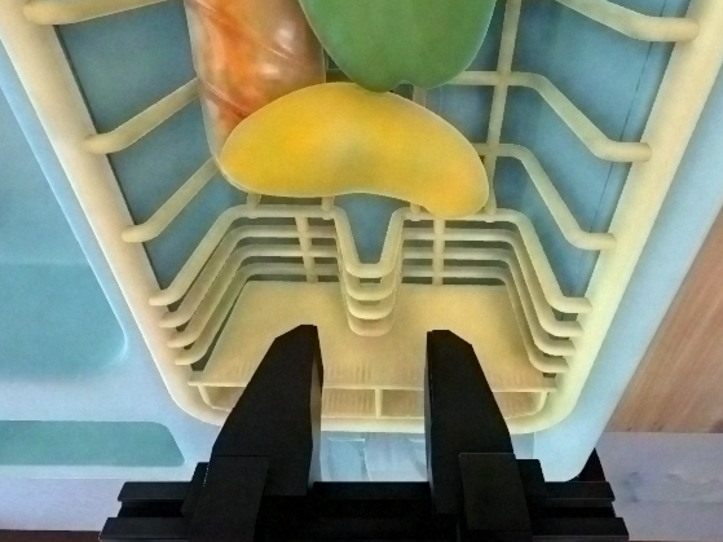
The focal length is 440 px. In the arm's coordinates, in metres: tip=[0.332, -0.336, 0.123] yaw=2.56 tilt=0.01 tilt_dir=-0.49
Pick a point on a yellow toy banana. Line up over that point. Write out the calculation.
Yellow toy banana: pixel (347, 130)
Where the gripper would land: (380, 224)
Offset right in the picture ~ -0.004 m
Offset up in the picture ~ 0.063 m
Picture right, in the arm's axes = (cos(yaw), sin(yaw)) = (cos(2.56), sin(2.56)) = (-0.836, 0.549)
Picture up, in the arm's axes = (-sin(yaw), cos(yaw)) = (-0.549, -0.836)
Move = offset right * picture right + offset up * picture up = -0.004 * (-0.836, 0.549) + 0.063 * (-0.549, -0.836) = (-0.031, -0.055) m
Target = tip + move = (0.332, -0.336) + (-0.031, -0.055) = (0.301, -0.391) m
Length of the move = sqrt((-0.031)**2 + (-0.055)**2) = 0.063 m
Lined up before moving (within 0.02 m)? 0.063 >= 0.02, so no
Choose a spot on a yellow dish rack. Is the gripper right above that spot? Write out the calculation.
Yellow dish rack: pixel (357, 370)
Where the gripper would land: (380, 224)
Offset right in the picture ~ -0.005 m
Offset up in the picture ~ -0.019 m
Picture right, in the arm's axes = (cos(yaw), sin(yaw)) = (cos(2.56), sin(2.56)) = (-0.836, 0.549)
Picture up, in the arm's axes = (-sin(yaw), cos(yaw)) = (-0.549, -0.836)
Move = offset right * picture right + offset up * picture up = -0.005 * (-0.836, 0.549) + (-0.019) * (-0.549, -0.836) = (0.015, 0.013) m
Target = tip + move = (0.332, -0.336) + (0.015, 0.013) = (0.347, -0.323) m
Length of the move = sqrt(0.015**2 + 0.013**2) = 0.01985 m
Lined up (within 0.02 m)? 0.01985 < 0.02, so yes
